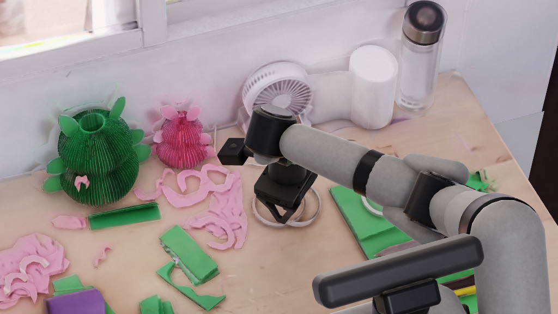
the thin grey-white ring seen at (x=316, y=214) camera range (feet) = 8
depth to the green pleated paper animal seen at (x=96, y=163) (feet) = 7
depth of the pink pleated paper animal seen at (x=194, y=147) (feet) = 8
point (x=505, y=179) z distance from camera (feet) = 8
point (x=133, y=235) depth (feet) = 7
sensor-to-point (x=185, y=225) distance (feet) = 7
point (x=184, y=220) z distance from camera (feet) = 8
